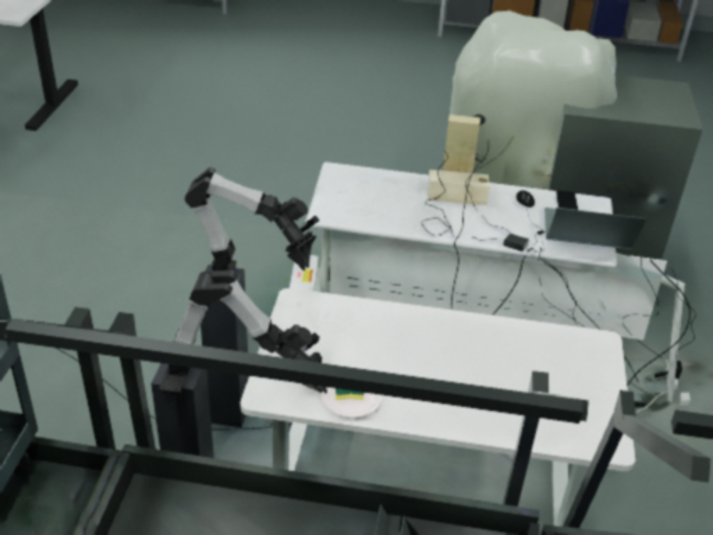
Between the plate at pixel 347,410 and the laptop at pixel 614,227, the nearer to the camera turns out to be the plate.
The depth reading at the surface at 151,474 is 2.65 metres.
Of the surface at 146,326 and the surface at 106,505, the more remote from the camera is the surface at 146,326.
